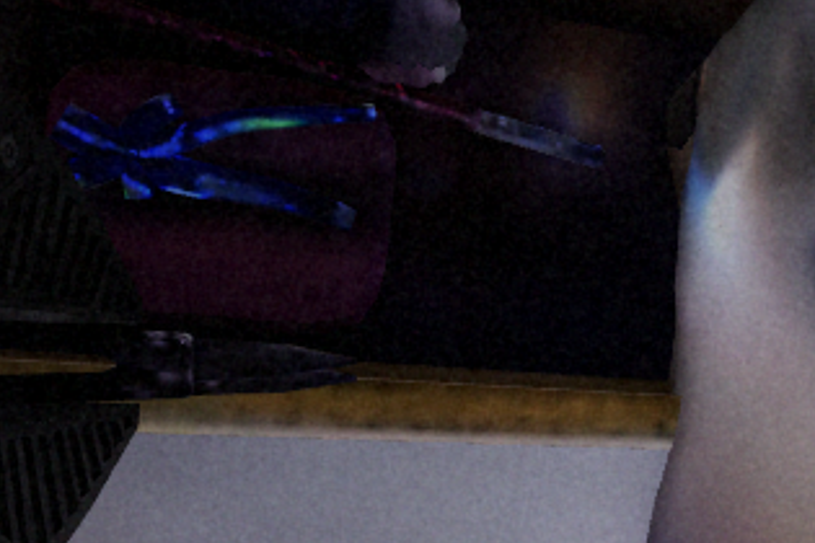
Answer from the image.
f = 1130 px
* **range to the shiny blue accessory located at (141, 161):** 33 cm
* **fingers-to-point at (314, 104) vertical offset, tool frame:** up by 8 cm
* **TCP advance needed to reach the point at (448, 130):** 20 cm
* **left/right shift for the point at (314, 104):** right by 1 cm
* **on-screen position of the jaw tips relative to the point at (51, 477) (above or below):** above
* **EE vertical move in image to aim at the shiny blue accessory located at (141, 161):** up
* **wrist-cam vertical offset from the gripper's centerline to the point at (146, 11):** up by 11 cm
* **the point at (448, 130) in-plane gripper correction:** right by 5 cm, up by 8 cm
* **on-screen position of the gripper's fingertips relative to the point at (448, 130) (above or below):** below
